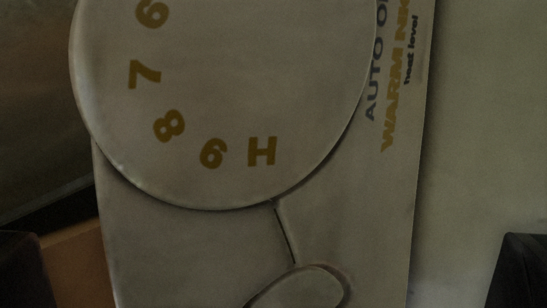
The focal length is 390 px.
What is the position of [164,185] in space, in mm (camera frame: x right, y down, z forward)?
(-19, 6, 69)

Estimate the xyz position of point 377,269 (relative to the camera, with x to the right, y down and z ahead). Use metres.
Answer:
(0.027, 0.029, 0.099)

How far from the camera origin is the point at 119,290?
2.85 inches

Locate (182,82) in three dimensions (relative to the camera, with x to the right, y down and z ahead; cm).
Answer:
(-1.5, -1.2, 6.4)

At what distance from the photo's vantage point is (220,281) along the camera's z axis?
8.0 cm

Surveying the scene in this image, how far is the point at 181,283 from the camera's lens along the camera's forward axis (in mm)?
77

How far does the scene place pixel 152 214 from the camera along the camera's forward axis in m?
0.072

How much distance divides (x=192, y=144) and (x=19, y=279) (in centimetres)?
3.7

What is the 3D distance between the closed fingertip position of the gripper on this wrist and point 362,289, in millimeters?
29

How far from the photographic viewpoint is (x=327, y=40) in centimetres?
7.2

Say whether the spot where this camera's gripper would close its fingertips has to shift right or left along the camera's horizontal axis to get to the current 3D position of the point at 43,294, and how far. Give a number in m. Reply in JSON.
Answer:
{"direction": "left", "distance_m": 0.042}

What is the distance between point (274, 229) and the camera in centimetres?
8.2

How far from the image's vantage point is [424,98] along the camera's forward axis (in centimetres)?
9.4

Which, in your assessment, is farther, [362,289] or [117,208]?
[362,289]

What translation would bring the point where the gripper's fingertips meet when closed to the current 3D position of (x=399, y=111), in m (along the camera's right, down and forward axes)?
(0.030, -0.028, 0.003)

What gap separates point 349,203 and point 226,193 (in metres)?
0.030

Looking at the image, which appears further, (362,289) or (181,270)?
(362,289)

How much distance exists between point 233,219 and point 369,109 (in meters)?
0.037

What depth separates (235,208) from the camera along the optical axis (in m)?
0.078

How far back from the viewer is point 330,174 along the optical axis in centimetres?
8.3

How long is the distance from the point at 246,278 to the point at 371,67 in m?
0.052

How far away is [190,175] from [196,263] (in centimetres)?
1.9

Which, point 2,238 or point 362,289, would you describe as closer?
point 2,238
